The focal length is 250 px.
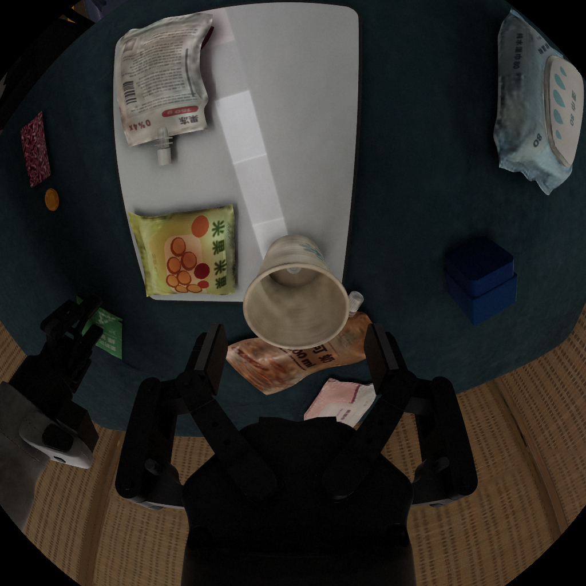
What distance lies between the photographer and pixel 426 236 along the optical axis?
0.227 meters

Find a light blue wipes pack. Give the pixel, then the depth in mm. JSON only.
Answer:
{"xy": [531, 146], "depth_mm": 121}

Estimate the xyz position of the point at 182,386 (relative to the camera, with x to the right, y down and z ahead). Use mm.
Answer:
(-49, 42, 99)

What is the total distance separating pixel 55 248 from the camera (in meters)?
0.225

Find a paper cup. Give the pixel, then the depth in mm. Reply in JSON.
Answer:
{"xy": [309, 307], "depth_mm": 219}

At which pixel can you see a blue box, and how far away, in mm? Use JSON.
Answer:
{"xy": [493, 279], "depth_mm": 182}

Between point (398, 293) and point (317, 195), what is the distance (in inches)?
5.65

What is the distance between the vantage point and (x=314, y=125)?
0.169 metres

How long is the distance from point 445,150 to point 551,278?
0.311 m

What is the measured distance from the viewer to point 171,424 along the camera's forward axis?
101 mm

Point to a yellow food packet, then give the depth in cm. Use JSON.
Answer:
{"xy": [171, 254], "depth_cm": 20.3}

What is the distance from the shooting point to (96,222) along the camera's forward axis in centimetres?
21.2

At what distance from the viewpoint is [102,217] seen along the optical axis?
21.0 centimetres

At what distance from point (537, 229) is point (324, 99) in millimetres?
311

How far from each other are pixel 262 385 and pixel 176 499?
0.280 meters

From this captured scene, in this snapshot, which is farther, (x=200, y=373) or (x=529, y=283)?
(x=529, y=283)

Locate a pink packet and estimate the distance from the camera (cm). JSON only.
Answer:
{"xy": [38, 170], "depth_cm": 16.4}

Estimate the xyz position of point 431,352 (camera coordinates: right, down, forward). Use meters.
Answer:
(0.206, 0.089, 0.325)

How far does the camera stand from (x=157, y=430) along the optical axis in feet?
0.277

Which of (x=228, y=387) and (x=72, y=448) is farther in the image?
(x=228, y=387)

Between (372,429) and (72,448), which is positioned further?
(72,448)

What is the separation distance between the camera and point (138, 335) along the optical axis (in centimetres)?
30.6
